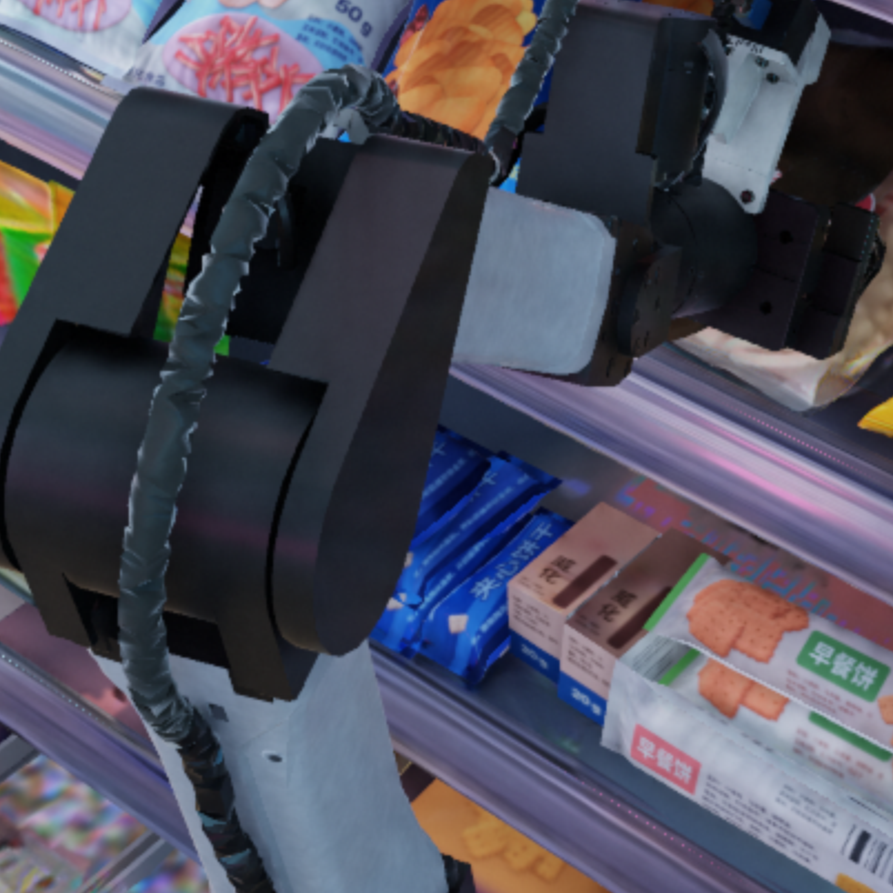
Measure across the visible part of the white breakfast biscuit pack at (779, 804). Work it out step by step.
Physical span ≈ 4.5 cm
Endpoints: (759, 839), (802, 766)
Span in pixels = √((802 − 759)² + (839 − 766)²) = 85 px
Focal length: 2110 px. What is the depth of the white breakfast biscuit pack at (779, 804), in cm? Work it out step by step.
Depth = focal length × physical span / span in pixels = 2110 × 4.5 / 85 = 111.7 cm
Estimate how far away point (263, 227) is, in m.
0.450
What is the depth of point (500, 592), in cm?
125.6
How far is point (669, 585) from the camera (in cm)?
123.8
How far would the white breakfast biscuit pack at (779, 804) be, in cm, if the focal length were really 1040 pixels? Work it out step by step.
Depth = focal length × physical span / span in pixels = 1040 × 4.5 / 85 = 55.1 cm
